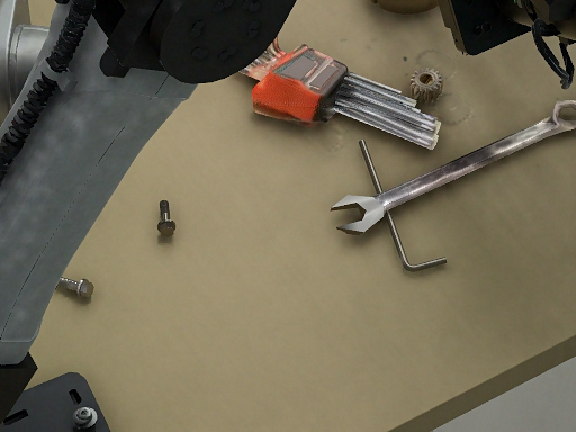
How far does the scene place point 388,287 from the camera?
1153 millimetres

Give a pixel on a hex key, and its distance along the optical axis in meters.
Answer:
(431, 263), 1.156 meters

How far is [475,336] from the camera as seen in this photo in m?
1.13

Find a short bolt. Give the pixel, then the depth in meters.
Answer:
(87, 291), 1.151 meters

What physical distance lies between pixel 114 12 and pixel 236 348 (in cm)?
30.7

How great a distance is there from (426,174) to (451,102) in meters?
0.07

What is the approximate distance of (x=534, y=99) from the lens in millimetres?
1233

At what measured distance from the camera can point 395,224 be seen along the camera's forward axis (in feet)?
3.87

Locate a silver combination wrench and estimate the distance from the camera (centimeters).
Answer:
(372,212), 117.4 centimeters

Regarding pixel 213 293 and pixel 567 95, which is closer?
pixel 213 293

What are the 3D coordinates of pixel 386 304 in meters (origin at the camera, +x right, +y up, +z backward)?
(0.058, -0.052, -1.146)

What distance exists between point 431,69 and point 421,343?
0.658 feet

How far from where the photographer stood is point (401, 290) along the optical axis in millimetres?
1151

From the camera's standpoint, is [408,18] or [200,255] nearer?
[200,255]

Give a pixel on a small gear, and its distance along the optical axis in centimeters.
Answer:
(429, 84), 123.0 centimeters

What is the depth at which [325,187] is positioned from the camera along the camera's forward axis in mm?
1200

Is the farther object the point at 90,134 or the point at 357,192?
the point at 357,192

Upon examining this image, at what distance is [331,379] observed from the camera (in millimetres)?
1117

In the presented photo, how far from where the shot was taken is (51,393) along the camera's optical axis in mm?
1104

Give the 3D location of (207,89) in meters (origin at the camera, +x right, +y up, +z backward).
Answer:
(-0.052, 0.081, -1.251)

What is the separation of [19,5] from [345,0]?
223mm
